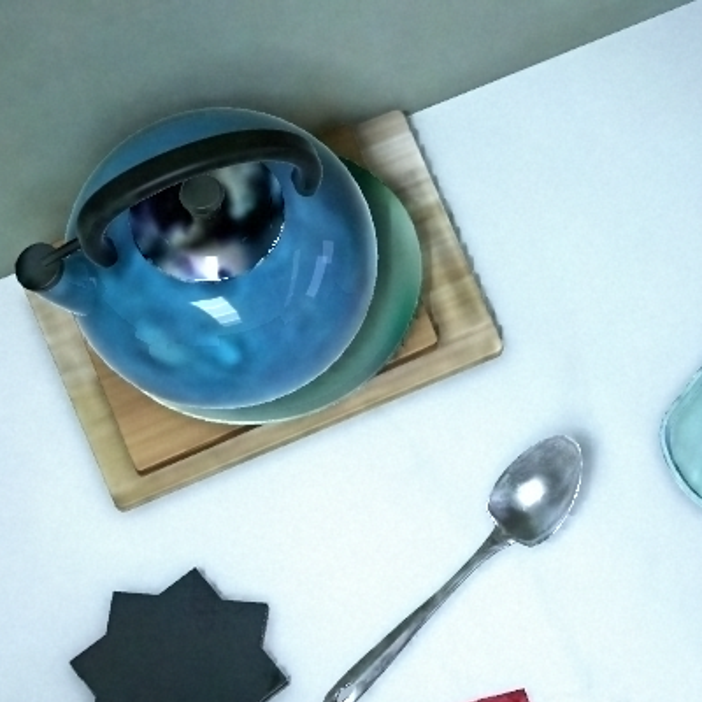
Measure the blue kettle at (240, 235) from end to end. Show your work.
True size ≈ 20.0 cm
Endpoints: (115, 372), (324, 145)
Size in the image = sqrt((324 - 115)^2 + (372 - 145)^2) = 309 px
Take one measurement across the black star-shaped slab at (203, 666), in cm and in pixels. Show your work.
True size ≈ 11.3 cm
Endpoints: (94, 698), (263, 649)
Size in the image = sqrt((263 - 94)^2 + (698 - 649)^2) = 176 px
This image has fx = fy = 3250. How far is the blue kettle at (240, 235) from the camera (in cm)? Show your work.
Distance = focal length * true size / size in the image = 3250 * 20.0 / 309 = 210.4 cm
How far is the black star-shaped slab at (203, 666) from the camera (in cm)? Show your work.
Distance = focal length * true size / size in the image = 3250 * 11.3 / 176 = 208.7 cm
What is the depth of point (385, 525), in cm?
214.7
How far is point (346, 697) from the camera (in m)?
2.100
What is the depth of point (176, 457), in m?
2.151
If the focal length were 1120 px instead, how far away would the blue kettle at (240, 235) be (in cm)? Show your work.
Distance = focal length * true size / size in the image = 1120 * 20.0 / 309 = 72.5 cm
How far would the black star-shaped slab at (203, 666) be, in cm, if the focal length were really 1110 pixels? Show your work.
Distance = focal length * true size / size in the image = 1110 * 11.3 / 176 = 71.3 cm
